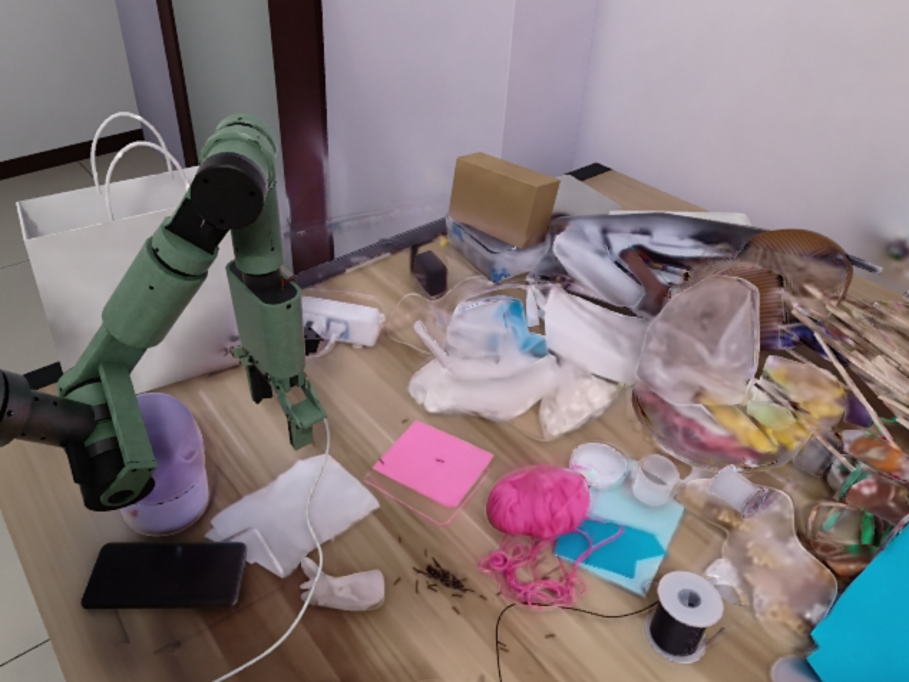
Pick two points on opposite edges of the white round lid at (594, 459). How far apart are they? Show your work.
True size ≈ 7.1 cm
Edges: (578, 445), (619, 482)
Size in pixels = √((619 − 578)² + (482 − 445)²) = 55 px
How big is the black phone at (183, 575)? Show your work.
True size ≈ 16.5 cm
Edges: (90, 575), (241, 575)
Size in pixels = 241 − 90 = 151 px
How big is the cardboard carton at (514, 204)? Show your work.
True size ≈ 17.8 cm
Edges: (453, 183), (550, 217)
Size in pixels = √((550 − 453)² + (217 − 183)²) = 103 px
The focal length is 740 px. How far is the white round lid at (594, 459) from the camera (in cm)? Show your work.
Depth = focal length × true size / size in pixels = 740 × 7.1 / 55 = 95.5 cm
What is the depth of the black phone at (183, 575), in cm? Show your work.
Depth = focal length × true size / size in pixels = 740 × 16.5 / 151 = 80.9 cm
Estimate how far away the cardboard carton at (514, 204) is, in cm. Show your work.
Depth = focal length × true size / size in pixels = 740 × 17.8 / 103 = 127.9 cm
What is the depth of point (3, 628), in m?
1.569
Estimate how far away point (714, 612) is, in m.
0.700
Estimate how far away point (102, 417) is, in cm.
70.3
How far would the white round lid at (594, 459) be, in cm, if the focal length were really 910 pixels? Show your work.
Depth = focal length × true size / size in pixels = 910 × 7.1 / 55 = 117.5 cm
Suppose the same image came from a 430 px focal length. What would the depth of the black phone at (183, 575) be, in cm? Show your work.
Depth = focal length × true size / size in pixels = 430 × 16.5 / 151 = 47.0 cm
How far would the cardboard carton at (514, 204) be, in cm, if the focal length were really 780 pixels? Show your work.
Depth = focal length × true size / size in pixels = 780 × 17.8 / 103 = 134.8 cm
